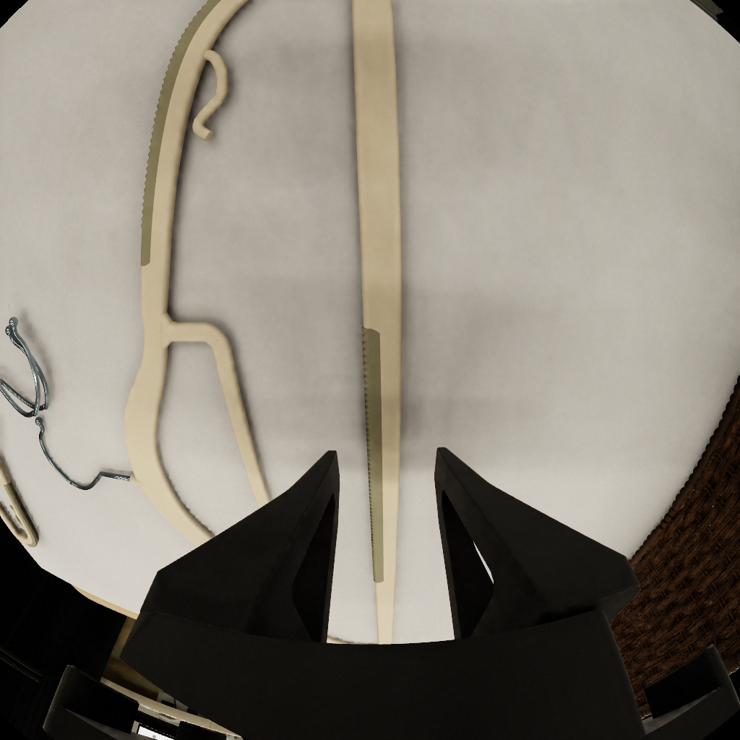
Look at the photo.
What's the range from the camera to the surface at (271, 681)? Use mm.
30 mm.

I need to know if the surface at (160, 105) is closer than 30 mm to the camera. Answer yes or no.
No.

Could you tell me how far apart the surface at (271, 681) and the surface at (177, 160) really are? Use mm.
125 mm.

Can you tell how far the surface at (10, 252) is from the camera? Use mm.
93 mm.

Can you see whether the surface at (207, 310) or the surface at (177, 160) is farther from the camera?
The surface at (207, 310).

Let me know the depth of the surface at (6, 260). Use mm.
94 mm.

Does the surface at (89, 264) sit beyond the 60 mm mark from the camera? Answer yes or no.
Yes.

